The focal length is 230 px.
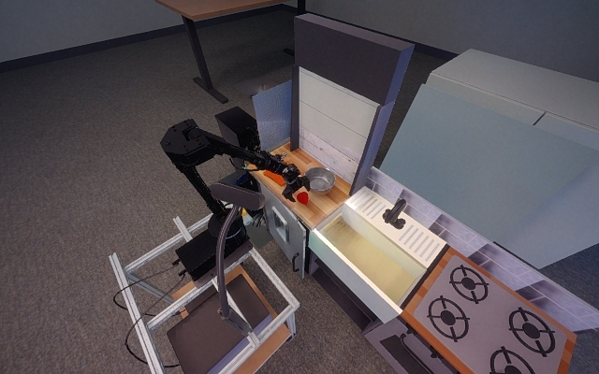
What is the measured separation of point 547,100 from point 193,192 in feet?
6.010

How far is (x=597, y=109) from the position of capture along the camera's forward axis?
0.836 metres

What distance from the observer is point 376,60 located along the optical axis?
0.520 m

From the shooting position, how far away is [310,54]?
0.660 meters

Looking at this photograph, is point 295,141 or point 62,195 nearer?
point 295,141

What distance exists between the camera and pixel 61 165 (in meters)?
1.669

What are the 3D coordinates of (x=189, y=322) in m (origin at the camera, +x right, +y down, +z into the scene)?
(-0.313, 0.385, 0.641)

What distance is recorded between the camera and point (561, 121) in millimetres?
806

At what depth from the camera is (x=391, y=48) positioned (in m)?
0.482

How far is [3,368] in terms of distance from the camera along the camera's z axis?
91.5 cm

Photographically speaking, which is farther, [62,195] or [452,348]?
[62,195]

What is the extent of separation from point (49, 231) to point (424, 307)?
193.2 centimetres

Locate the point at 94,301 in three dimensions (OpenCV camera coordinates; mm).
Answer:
(-977, 548, 1075)

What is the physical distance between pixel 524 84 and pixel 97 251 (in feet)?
7.335

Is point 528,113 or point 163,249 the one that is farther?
point 528,113

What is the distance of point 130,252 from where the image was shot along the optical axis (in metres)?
1.231

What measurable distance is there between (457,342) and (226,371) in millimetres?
553
